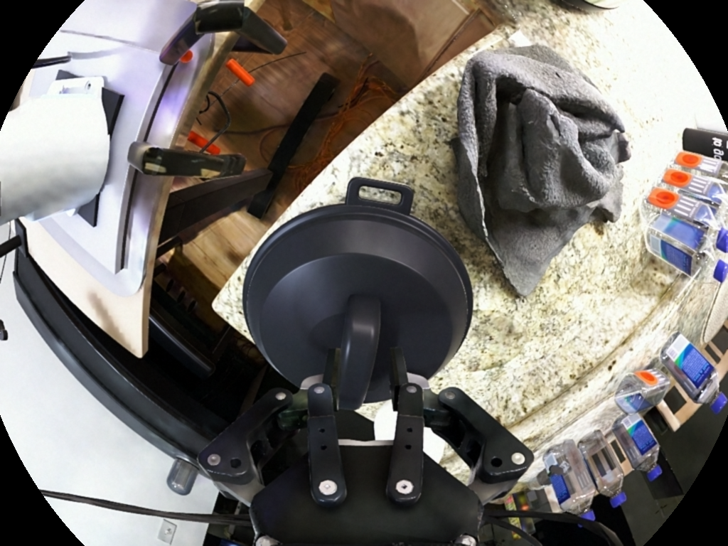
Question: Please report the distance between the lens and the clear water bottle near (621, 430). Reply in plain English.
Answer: The distance from the camera to the clear water bottle near (621, 430) comes out to 12 inches.

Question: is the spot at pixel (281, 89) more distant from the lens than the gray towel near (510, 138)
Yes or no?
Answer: Yes.

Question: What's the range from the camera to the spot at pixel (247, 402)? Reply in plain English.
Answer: The spot at pixel (247, 402) is at a depth of 50 inches.

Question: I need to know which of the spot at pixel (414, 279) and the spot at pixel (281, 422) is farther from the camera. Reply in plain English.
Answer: Comparing the spot at pixel (281, 422) and the spot at pixel (414, 279), the more distant object is the spot at pixel (414, 279).

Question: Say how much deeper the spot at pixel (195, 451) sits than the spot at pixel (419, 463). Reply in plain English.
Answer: The difference in camera distance, the spot at pixel (195, 451) minus the spot at pixel (419, 463), is 28 inches.

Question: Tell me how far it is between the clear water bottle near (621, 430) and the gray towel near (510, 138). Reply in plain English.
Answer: A straight line from the clear water bottle near (621, 430) to the gray towel near (510, 138) would be 24 inches long.

